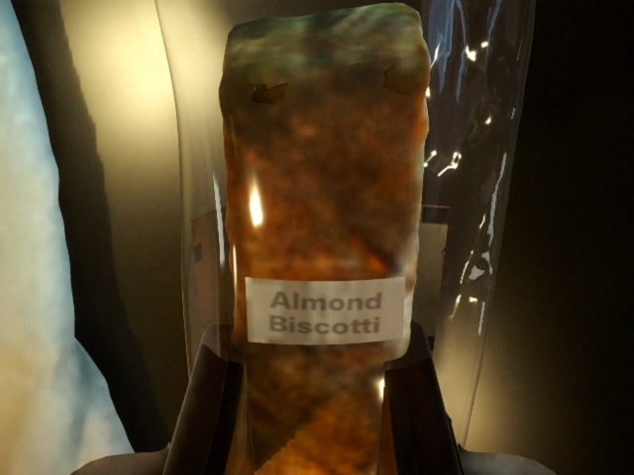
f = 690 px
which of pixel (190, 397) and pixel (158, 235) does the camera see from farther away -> Pixel (158, 235)
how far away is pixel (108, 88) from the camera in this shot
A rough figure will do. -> 15 centimeters
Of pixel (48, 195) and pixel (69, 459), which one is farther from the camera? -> Pixel (69, 459)
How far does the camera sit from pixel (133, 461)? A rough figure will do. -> 8 centimeters
